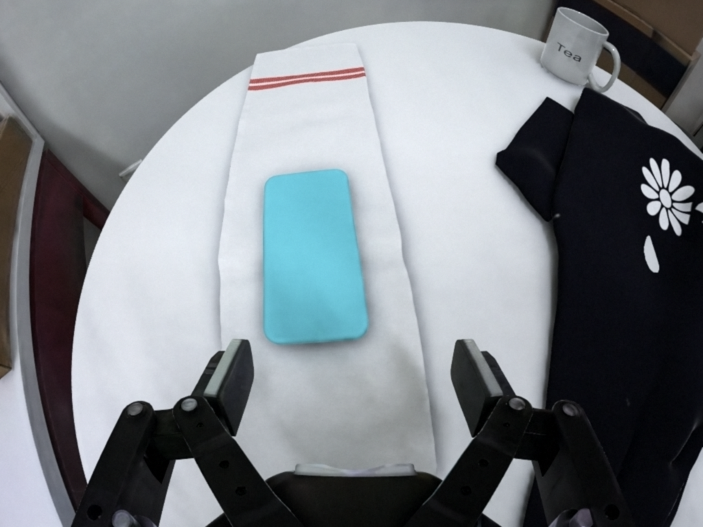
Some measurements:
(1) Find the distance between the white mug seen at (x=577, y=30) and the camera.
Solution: I'd say 290 mm.
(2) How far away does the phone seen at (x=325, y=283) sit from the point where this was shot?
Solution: I'd say 225 mm.
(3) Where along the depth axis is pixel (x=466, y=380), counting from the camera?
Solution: Maybe 115 mm.
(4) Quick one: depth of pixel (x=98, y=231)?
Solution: Close to 699 mm.
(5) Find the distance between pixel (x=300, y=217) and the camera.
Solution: Estimated at 249 mm.
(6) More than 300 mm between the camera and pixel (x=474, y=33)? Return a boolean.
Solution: true
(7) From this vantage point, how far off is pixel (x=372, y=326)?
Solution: It's roughly 222 mm from the lens.
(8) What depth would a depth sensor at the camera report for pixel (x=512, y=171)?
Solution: Approximately 273 mm.
